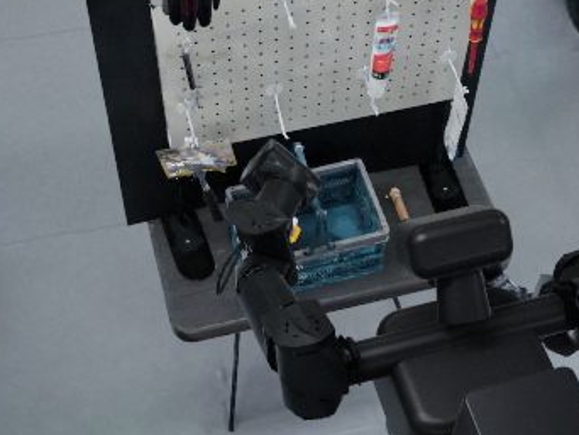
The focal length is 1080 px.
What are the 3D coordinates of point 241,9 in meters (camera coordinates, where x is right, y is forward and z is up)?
(-0.083, 1.868, 0.358)

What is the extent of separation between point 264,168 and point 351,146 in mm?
447

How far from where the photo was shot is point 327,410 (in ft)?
4.942

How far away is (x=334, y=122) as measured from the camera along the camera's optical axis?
2.266 metres

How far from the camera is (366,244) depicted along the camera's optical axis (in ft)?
7.209

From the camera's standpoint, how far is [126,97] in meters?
2.039

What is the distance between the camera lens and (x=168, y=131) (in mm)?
2085

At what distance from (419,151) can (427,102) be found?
8.34 inches

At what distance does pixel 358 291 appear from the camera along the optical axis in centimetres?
227.9

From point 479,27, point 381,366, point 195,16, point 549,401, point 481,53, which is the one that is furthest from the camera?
point 481,53

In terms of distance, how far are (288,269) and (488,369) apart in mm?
395

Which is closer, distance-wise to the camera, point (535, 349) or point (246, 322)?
point (535, 349)

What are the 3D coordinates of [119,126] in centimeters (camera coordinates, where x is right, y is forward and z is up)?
(-33.0, 209.9, 17.7)

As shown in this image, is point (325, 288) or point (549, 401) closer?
point (549, 401)

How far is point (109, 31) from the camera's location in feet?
6.204

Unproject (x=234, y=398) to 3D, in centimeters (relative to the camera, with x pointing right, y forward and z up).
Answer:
(-14.5, 282.2, -47.7)

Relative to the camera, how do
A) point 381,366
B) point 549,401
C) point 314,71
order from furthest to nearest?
point 314,71
point 381,366
point 549,401

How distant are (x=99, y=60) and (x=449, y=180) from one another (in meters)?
0.883

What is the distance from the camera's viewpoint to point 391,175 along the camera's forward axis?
8.052 ft

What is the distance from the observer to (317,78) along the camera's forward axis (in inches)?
81.44

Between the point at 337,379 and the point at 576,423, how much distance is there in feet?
1.106

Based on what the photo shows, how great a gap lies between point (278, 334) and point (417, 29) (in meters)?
0.797

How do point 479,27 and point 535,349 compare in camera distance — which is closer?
point 535,349
